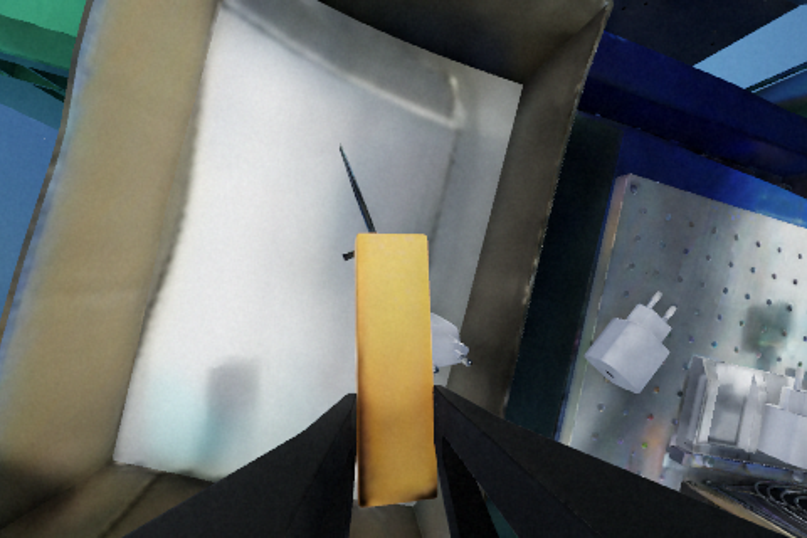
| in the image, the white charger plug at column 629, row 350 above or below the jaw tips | above |
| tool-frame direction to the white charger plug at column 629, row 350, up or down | down |
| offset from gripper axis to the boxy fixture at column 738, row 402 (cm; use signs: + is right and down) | +31.6, +10.4 |
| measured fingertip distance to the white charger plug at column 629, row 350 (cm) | 22.5 |
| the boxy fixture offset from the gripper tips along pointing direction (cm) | 15.1 |
